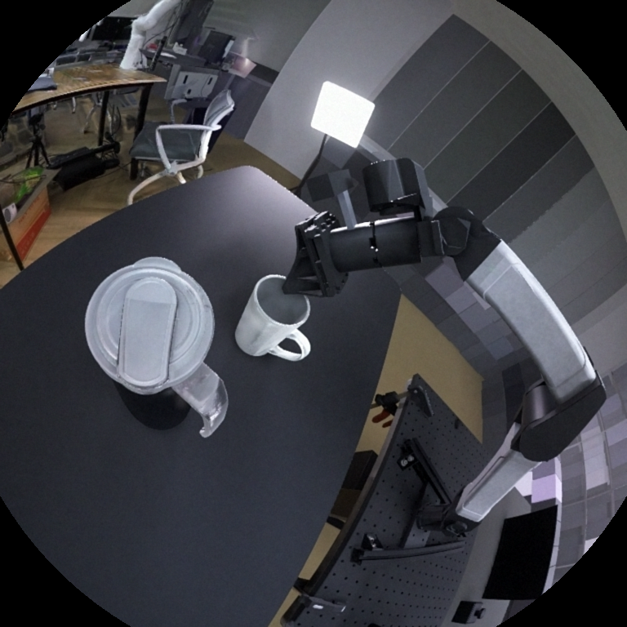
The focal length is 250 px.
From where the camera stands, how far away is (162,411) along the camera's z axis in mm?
178

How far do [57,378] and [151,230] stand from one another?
334 millimetres

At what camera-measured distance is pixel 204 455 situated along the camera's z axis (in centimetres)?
28.5

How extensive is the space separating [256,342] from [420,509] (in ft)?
1.579

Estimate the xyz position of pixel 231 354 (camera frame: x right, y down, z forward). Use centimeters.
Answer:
(-13.4, 6.7, 39.0)

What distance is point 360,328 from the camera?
23.20 inches

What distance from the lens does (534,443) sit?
0.174 m

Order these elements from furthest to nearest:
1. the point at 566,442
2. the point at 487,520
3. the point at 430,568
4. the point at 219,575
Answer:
1. the point at 487,520
2. the point at 430,568
3. the point at 219,575
4. the point at 566,442

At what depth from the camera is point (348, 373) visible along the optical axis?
0.498 m

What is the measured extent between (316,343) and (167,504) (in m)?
0.389

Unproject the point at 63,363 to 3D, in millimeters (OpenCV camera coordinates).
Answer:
(-360, 72, 225)

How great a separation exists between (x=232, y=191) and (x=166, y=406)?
2.024 feet

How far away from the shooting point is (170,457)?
0.259 m

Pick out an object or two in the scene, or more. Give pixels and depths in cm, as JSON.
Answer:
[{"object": "white mug", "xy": [264, 309], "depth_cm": 41.6}, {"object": "light grey lid", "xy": [162, 338], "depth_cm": 12.5}]

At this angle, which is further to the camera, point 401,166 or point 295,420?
point 295,420

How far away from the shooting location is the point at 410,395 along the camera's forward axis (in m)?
0.563

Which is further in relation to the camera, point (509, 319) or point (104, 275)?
point (104, 275)

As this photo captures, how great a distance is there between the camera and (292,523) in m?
0.285
